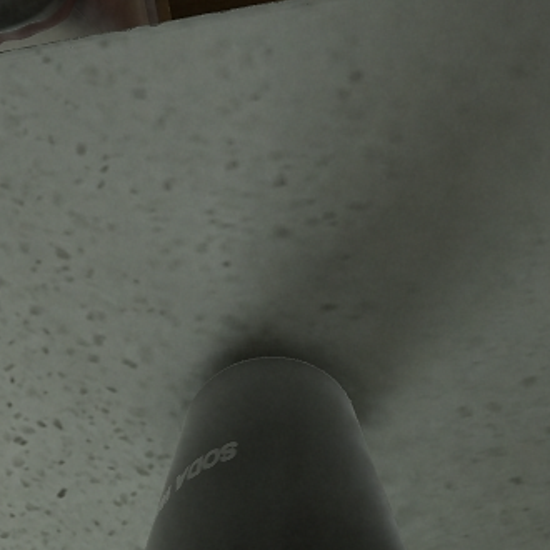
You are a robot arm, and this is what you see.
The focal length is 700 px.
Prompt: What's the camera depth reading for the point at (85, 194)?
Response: 22.7 cm

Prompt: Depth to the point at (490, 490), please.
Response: 24.3 cm

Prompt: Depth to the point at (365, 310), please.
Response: 23.3 cm

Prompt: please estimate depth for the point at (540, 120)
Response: 22.5 cm

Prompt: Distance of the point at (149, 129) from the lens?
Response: 22.4 cm

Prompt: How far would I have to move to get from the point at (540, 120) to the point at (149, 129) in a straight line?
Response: 12.4 cm

